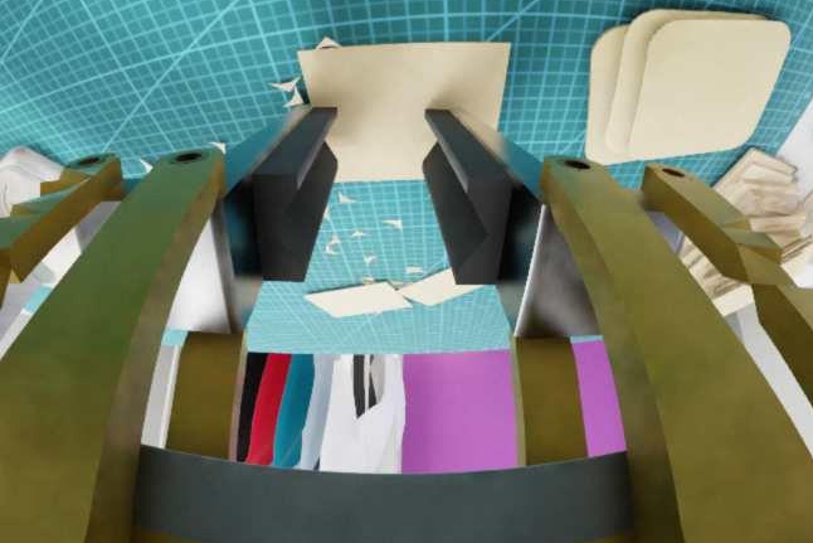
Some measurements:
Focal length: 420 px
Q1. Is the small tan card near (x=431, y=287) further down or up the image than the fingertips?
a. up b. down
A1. b. down

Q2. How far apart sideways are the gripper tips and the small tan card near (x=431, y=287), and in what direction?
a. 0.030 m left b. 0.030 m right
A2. b. 0.030 m right

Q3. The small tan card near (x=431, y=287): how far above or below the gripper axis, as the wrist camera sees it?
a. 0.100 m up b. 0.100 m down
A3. b. 0.100 m down

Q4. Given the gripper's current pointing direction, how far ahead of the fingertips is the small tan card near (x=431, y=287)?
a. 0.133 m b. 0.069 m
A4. b. 0.069 m

